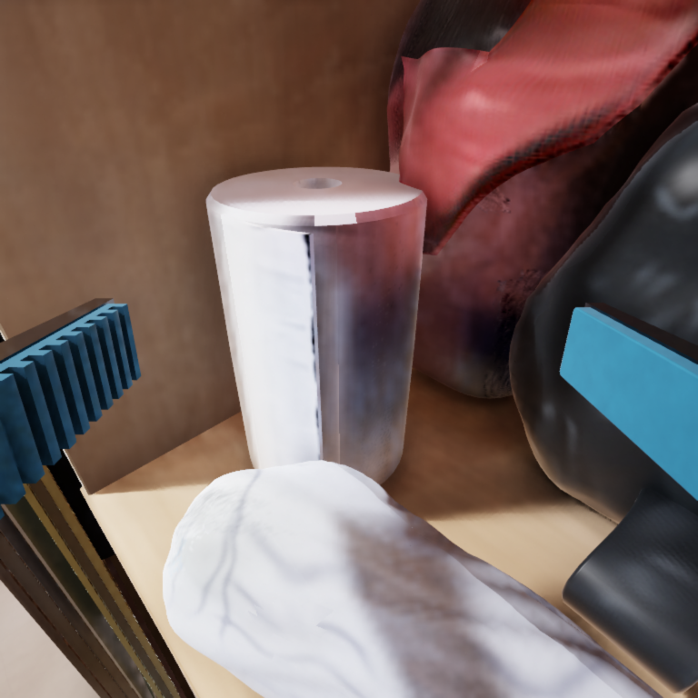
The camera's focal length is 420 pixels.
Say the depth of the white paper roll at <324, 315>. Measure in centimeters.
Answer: 14.0
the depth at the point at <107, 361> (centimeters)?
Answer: 7.8
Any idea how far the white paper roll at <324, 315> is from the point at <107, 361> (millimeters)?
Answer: 73
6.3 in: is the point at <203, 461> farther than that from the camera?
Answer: Yes.
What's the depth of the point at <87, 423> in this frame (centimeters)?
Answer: 7.1
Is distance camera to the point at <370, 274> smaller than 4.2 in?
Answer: No.
